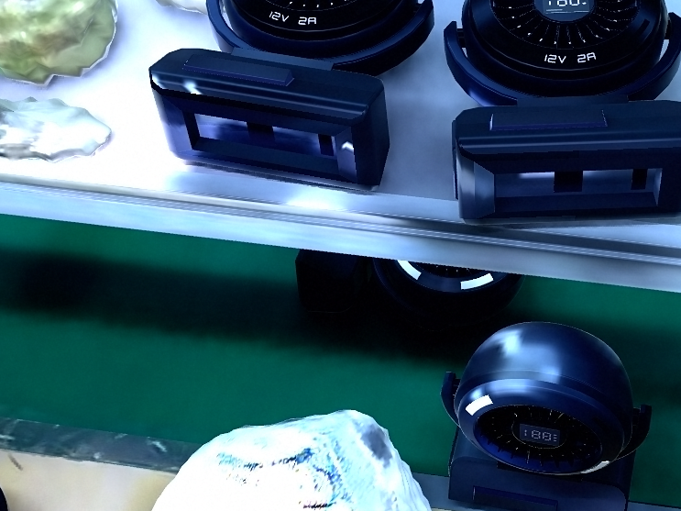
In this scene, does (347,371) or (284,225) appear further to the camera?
(347,371)

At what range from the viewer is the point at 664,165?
109.1cm

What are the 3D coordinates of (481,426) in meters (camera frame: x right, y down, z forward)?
(0.147, 0.177, 1.388)

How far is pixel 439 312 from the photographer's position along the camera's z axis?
1629 mm

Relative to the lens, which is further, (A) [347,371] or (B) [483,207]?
(A) [347,371]

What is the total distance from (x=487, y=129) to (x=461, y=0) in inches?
11.63

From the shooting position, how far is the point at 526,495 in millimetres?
1474

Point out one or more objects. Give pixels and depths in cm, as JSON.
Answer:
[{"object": "fan", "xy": [319, 119], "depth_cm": 114.0}]

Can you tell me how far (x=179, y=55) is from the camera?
3.948 feet

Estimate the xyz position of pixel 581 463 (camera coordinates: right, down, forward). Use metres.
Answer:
(0.250, 0.216, 1.379)

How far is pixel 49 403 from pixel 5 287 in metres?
0.198

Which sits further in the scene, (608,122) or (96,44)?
(96,44)

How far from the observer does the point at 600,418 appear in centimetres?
129.9

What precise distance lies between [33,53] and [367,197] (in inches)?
13.91

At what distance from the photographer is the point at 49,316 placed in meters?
1.762

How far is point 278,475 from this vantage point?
4.654 feet

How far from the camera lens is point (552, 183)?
3.732 ft

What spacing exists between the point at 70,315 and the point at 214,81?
26.93 inches
